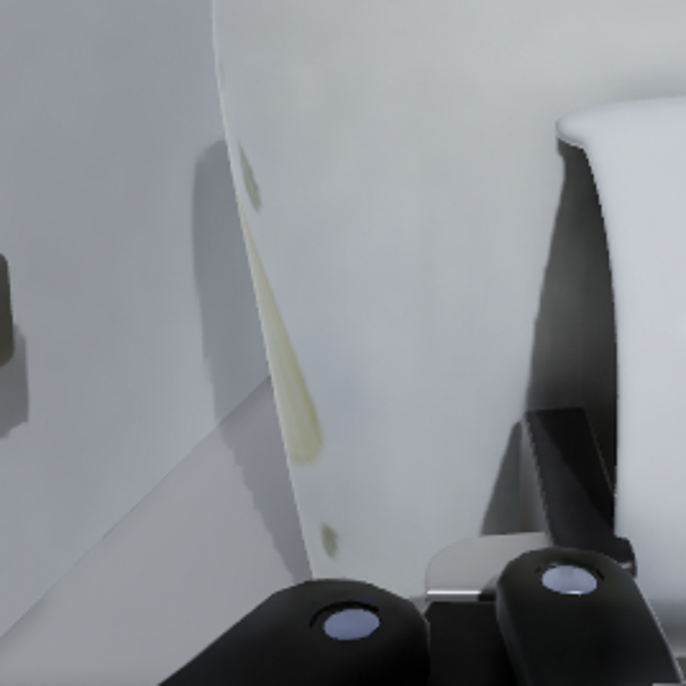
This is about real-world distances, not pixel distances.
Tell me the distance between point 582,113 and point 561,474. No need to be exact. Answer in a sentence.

They're about 4 cm apart.

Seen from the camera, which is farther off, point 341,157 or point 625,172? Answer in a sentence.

It would be point 341,157.

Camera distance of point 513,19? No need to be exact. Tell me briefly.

Depth: 15 cm.

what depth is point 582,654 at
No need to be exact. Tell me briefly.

Roughly 12 cm.

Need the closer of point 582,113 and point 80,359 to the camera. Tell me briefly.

Going with point 582,113.

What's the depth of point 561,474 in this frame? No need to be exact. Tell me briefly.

Around 15 cm.

